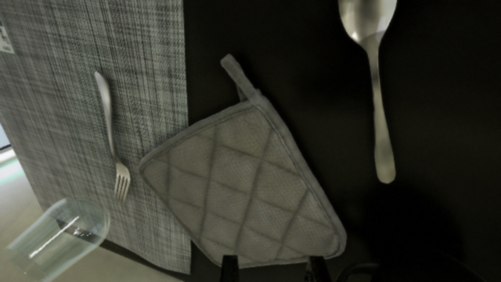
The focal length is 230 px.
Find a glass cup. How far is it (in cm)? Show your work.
Pixel: (59, 222)
Endpoints: (40, 215), (79, 259)
Size in the image = √((79 − 40)² + (259 − 215)²) = 59 px
True size ≈ 8.0 cm
Depth = focal length × true size / size in the image = 230 × 8.0 / 59 = 31.2 cm
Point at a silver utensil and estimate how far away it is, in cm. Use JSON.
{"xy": [356, 15], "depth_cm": 15.8}
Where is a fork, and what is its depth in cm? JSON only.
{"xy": [120, 164], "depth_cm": 31.0}
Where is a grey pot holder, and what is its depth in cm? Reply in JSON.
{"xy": [237, 194], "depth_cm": 26.3}
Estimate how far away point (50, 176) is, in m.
0.39
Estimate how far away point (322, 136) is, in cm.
20.9
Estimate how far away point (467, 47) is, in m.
0.15
